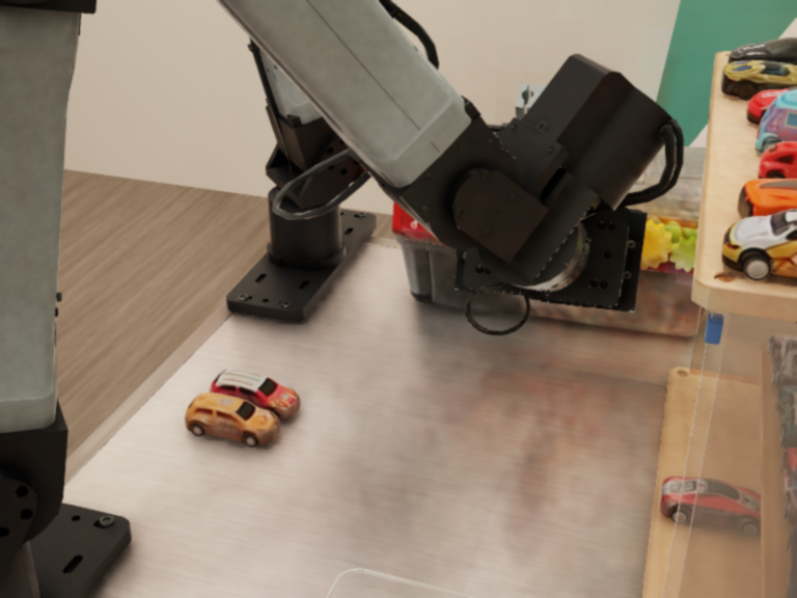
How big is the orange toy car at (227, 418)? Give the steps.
Actual size ≈ 6.6 cm
Endpoints: (185, 410), (280, 429)
Size in pixels = √((280 - 185)² + (429 - 410)²) = 97 px
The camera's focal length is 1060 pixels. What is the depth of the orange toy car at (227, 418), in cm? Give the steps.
Depth = focal length · actual size / size in pixels = 1060 · 6.6 / 97 = 72.1 cm
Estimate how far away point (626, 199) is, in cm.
62.0
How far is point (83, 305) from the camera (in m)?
2.282
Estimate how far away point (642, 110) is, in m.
0.571
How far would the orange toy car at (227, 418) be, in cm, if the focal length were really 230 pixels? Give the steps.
Depth = focal length · actual size / size in pixels = 230 · 6.6 / 97 = 15.6 cm
